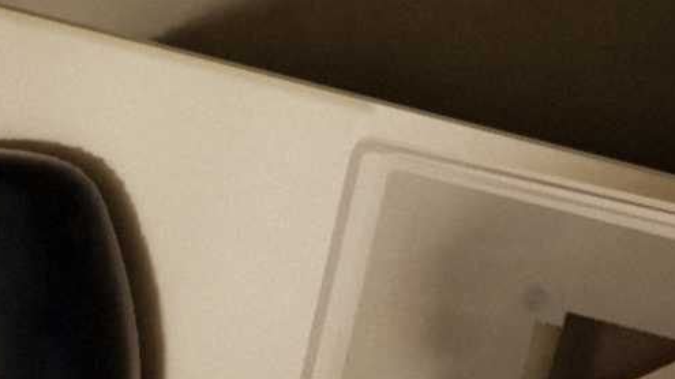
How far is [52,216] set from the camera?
22.4 centimetres

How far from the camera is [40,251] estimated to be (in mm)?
222

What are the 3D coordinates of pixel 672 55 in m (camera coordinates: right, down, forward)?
(0.325, -0.130, 0.954)

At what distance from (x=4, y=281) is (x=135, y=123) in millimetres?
49

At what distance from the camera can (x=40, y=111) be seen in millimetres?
242

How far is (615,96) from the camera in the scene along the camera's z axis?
961mm

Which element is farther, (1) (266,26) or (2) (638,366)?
(1) (266,26)

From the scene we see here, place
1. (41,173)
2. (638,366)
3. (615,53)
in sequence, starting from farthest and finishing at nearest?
(615,53), (41,173), (638,366)

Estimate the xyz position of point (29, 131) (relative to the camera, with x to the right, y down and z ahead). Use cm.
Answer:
(-7.5, -1.4, 24.3)

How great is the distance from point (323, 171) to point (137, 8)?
2.559 ft

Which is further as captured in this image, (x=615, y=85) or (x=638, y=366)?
(x=615, y=85)

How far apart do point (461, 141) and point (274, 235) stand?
0.167 ft

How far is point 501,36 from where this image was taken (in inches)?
37.80

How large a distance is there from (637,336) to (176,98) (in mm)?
119

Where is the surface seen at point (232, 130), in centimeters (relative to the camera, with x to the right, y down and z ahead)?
(-2.5, -1.4, 24.0)

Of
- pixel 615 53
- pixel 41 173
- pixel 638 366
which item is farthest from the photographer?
pixel 615 53

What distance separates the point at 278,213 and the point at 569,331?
77 millimetres

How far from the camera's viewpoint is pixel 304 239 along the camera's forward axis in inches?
9.56

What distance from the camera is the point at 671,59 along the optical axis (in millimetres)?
954

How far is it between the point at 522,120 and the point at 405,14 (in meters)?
0.155

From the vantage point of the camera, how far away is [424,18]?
962 mm

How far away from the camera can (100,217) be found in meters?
0.235

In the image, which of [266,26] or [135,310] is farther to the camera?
[266,26]
